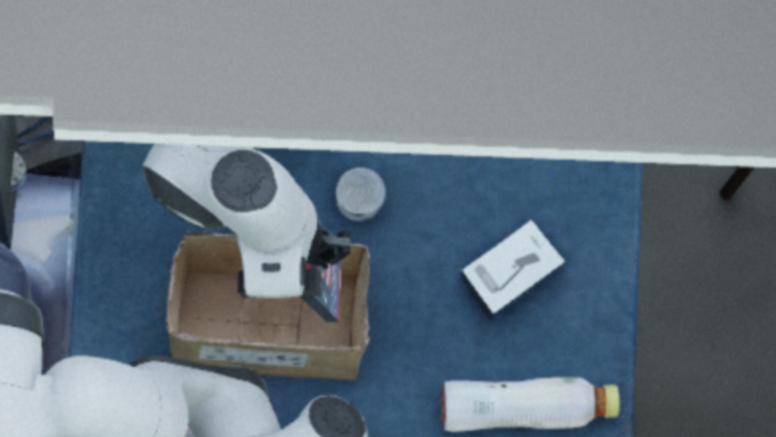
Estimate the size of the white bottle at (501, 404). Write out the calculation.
Actual size ≈ 20.4 cm
Edge pixels: (441, 406), (607, 401)
Apparent size = √((607 - 441)² + (406 - 401)²) = 166 px
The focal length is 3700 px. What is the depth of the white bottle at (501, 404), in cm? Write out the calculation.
Depth = focal length · actual size / apparent size = 3700 · 20.4 / 166 = 454.7 cm
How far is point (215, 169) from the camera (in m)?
3.99
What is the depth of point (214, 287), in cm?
460.7
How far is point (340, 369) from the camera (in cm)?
453.7
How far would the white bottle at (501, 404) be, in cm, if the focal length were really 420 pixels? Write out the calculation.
Depth = focal length · actual size / apparent size = 420 · 20.4 / 166 = 51.6 cm
